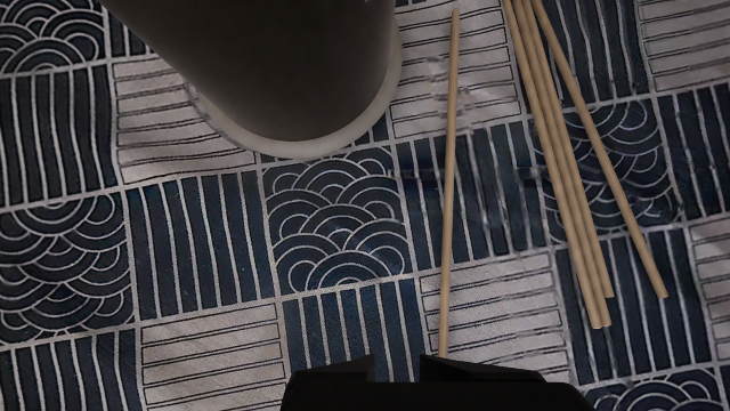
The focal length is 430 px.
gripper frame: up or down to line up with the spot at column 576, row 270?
Up
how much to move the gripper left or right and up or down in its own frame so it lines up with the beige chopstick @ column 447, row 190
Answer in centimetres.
3.3 centimetres to the right / 7.1 centimetres up
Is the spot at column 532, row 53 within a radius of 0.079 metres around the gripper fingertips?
No
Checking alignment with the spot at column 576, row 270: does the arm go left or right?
Right
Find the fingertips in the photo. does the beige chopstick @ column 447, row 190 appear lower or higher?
Higher
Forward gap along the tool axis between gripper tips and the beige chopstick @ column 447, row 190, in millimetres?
66 millimetres
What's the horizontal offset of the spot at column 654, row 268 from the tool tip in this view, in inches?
5.7 inches to the right
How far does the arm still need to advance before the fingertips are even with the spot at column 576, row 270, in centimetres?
6.0 centimetres
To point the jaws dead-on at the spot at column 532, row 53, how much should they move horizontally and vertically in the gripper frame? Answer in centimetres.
8.2 centimetres to the right / 14.8 centimetres up
